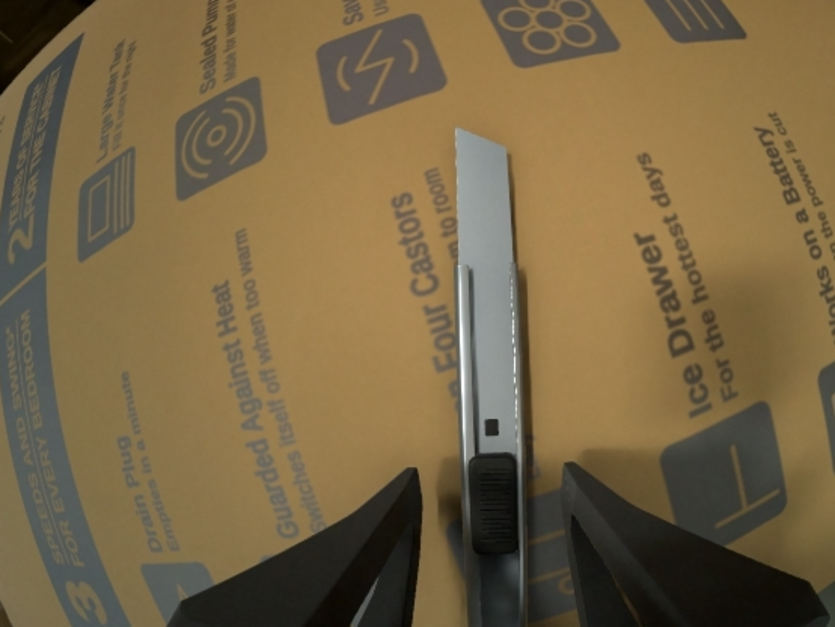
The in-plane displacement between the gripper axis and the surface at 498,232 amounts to 0.2 centimetres to the right and 6.2 centimetres up.
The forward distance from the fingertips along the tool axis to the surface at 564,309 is 3.0 centimetres.
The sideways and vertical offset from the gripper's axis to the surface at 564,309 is 2.2 centimetres to the right and 4.0 centimetres up.
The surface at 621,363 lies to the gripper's right.
